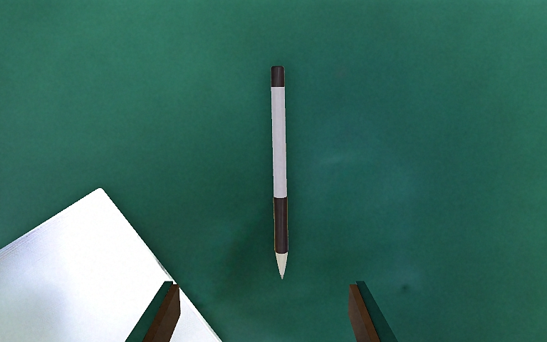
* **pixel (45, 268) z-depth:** 253 mm.
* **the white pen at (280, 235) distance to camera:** 244 mm.
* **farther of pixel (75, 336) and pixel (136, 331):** Pixel (75, 336).
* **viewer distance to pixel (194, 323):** 262 mm.
